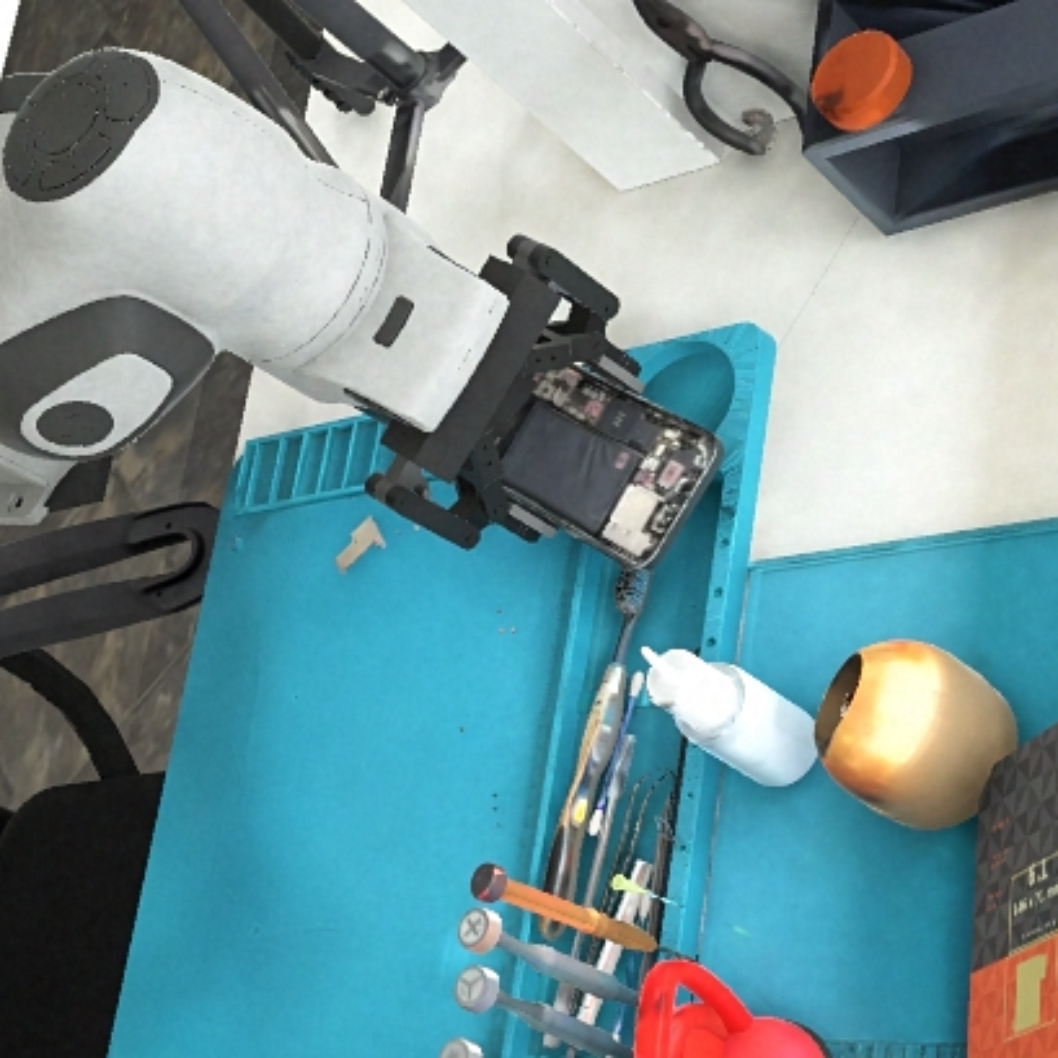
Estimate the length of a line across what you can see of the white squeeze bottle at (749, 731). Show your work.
Actual size ≈ 3.7 cm
Opposite edges: (729, 764), (775, 690)
Apparent size = √((775 − 729)² + (764 − 690)²) = 87 px
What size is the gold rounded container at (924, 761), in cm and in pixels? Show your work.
Actual size ≈ 7.4 cm
Opposite edges: (830, 683), (988, 778)
Apparent size = √((988 − 830)² + (778 − 683)²) = 184 px
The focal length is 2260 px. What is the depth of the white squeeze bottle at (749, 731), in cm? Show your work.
Depth = focal length × actual size / apparent size = 2260 × 3.7 / 87 = 96.1 cm
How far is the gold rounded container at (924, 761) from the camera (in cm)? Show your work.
Depth = focal length × actual size / apparent size = 2260 × 7.4 / 184 = 90.9 cm
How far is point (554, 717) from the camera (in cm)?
107.6
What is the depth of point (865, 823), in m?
0.95
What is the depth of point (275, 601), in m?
1.26
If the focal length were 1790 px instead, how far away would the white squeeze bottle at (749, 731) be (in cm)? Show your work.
Depth = focal length × actual size / apparent size = 1790 × 3.7 / 87 = 76.1 cm
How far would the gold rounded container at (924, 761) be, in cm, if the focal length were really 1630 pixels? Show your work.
Depth = focal length × actual size / apparent size = 1630 × 7.4 / 184 = 65.6 cm
